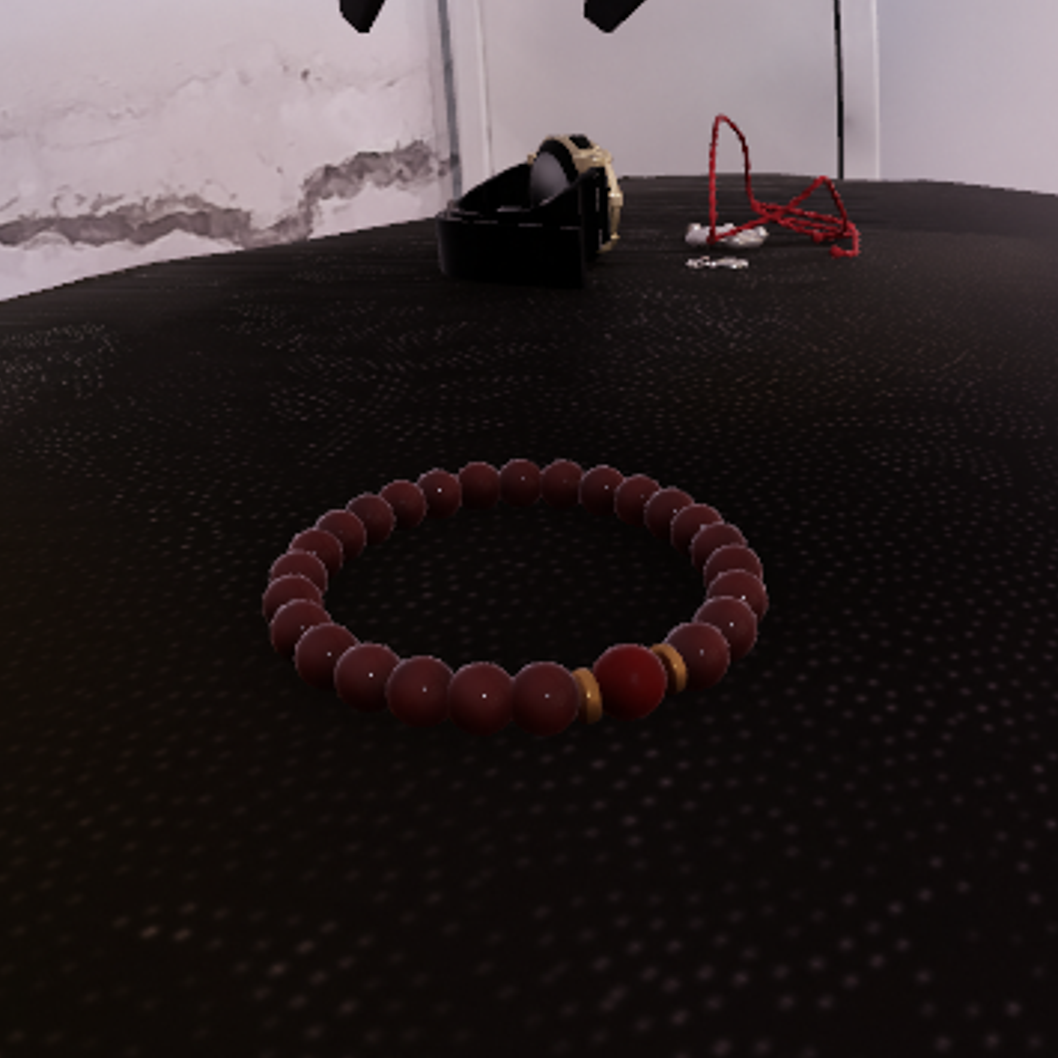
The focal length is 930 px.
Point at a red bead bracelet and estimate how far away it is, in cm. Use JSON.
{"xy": [549, 695], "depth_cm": 8.6}
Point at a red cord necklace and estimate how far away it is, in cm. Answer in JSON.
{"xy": [734, 233], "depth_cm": 33.0}
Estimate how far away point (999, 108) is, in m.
1.21
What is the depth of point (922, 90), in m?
1.30
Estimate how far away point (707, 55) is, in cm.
155.7
